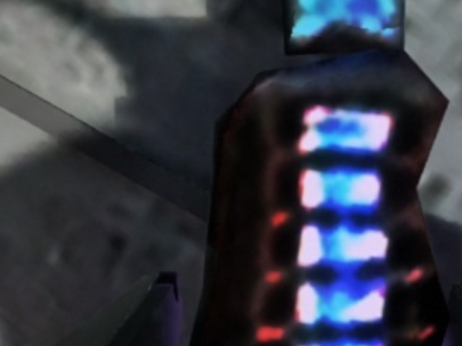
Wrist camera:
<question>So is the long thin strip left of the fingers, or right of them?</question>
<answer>left</answer>
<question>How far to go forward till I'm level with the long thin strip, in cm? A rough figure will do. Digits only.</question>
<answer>5</answer>
